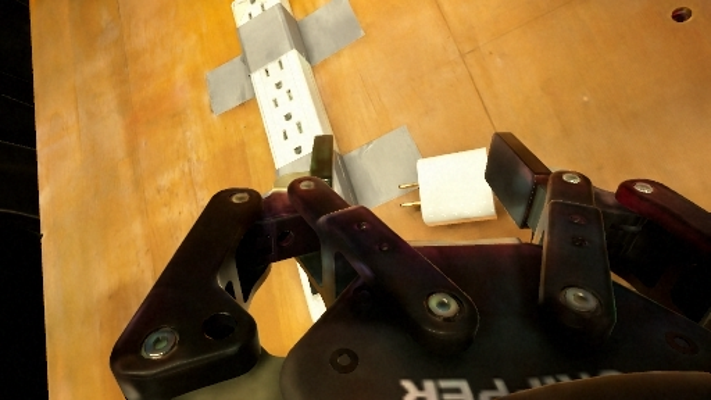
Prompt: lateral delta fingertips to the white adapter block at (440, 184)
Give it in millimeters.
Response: Right 32 millimeters.

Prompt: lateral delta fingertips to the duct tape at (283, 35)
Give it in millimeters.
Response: Left 67 millimeters.

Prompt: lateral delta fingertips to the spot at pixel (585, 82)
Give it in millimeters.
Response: Right 124 millimeters.

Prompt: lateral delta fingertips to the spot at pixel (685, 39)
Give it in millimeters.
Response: Right 171 millimeters.

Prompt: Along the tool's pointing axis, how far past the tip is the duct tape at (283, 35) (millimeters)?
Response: 176 millimeters.

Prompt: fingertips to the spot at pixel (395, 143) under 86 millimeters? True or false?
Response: False.

